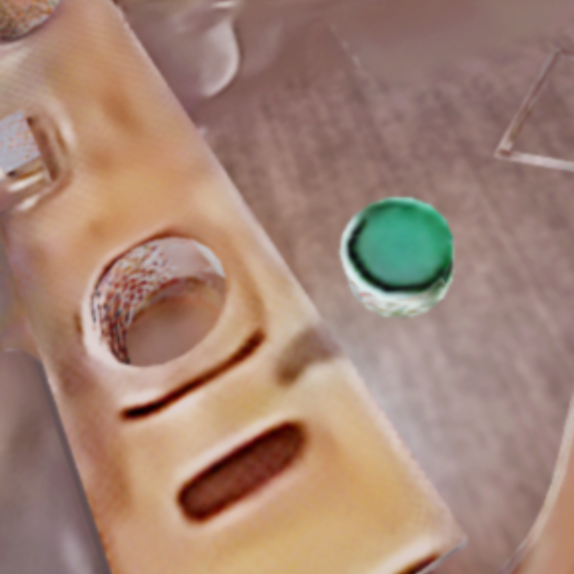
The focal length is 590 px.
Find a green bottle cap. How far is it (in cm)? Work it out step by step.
Position in the image: (387, 250)
Edges: (396, 197), (396, 316)
Apparent span = 316 - 197 = 119 px
Physical span ≈ 3.0 cm
Distance = focal length · physical span / apparent span = 590 · 3.0 / 119 = 14.9 cm
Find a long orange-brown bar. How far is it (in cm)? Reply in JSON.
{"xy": [321, 503], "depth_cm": 11.1}
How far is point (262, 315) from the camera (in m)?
0.13
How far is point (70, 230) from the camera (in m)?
0.16
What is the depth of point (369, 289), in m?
0.14
